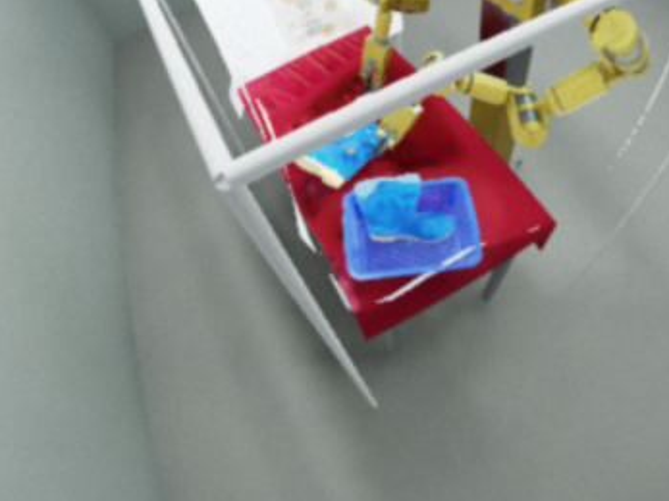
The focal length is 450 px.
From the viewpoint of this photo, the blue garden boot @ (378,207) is 1.13 m away.
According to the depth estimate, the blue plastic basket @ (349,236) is 1.18 m from the camera.
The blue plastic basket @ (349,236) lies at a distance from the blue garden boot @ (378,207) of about 0.12 m.
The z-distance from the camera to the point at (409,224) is 1.19 m.
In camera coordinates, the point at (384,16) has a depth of 1.17 m.
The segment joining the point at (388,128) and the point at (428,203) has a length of 0.25 m.
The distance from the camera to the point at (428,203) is 1.27 m.
